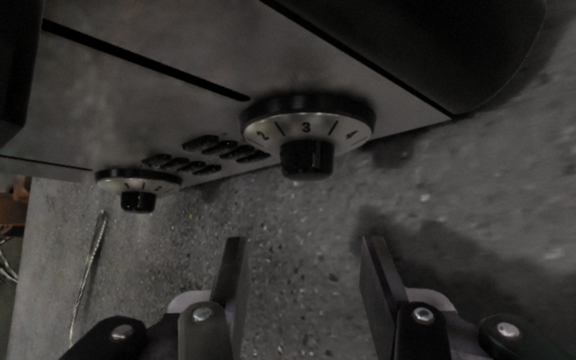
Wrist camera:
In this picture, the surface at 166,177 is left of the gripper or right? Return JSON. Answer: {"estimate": "left"}
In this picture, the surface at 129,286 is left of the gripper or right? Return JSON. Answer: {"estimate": "left"}
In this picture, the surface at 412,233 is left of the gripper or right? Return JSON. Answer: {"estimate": "right"}
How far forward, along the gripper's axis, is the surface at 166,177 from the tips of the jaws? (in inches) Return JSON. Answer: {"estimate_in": 3.5}
